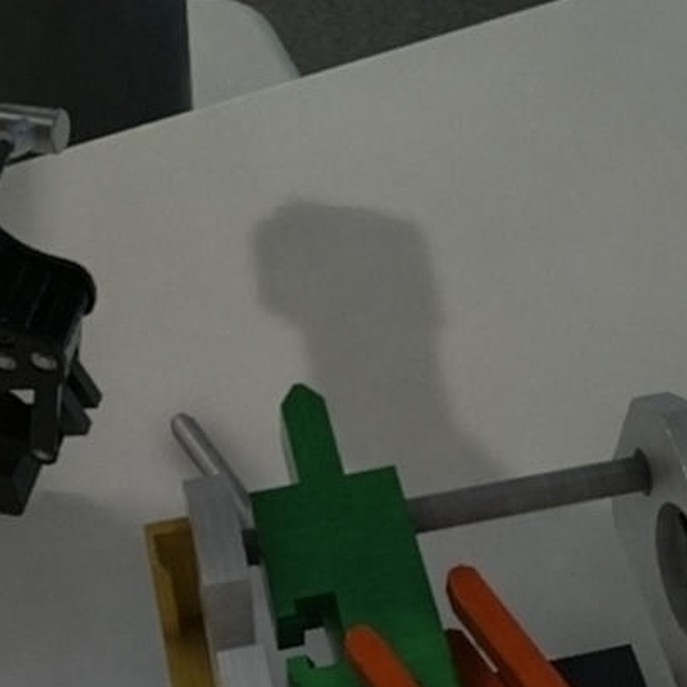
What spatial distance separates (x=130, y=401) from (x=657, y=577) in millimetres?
187

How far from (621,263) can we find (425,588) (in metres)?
0.218

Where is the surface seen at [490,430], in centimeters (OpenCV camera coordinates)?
(4.4, 2.6, 45.4)

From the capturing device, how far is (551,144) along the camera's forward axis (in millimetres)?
524

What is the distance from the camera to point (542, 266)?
0.492 metres

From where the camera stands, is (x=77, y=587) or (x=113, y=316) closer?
(x=77, y=587)

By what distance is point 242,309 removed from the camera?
0.479 metres

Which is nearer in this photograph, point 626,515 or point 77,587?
point 626,515

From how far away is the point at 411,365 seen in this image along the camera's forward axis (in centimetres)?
46.7

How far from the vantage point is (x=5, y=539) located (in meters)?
0.429

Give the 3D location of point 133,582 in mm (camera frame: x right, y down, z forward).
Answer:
(-59, 67, 422)

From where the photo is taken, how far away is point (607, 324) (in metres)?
0.478

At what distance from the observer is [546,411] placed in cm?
45.8

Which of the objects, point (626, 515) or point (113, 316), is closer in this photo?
point (626, 515)

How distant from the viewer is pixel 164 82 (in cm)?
83.1

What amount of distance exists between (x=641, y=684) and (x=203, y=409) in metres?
0.153
